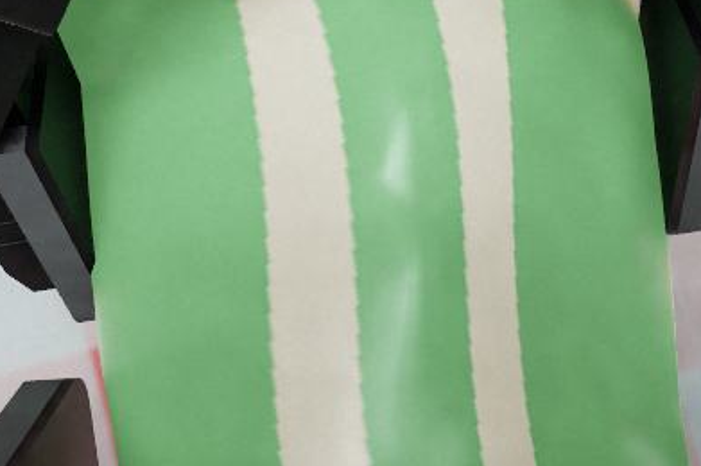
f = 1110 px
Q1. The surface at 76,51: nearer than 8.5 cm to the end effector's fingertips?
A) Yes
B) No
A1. A

